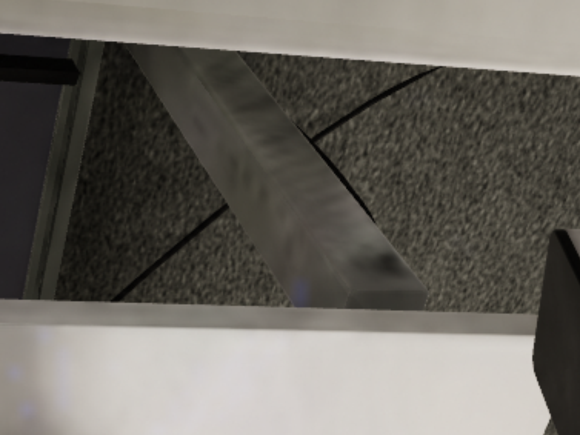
Which is closest to the camera between the surface at (313, 232) and the surface at (346, 132)? -> Out of the surface at (313, 232) and the surface at (346, 132), closest to the camera is the surface at (313, 232).
How distant is the surface at (313, 232) from the surface at (346, 132)? -> The distance from the surface at (346, 132) to the surface at (313, 232) is 792 mm.
Please tell me whether the surface at (410, 369) or the surface at (62, 209) is farther from the camera. -> Between the surface at (62, 209) and the surface at (410, 369), the one that lies farther from the camera is the surface at (62, 209).
At what distance from the camera does the surface at (96, 182) appear? -> From the viewpoint of this photo, the surface at (96, 182) is 1375 mm away.
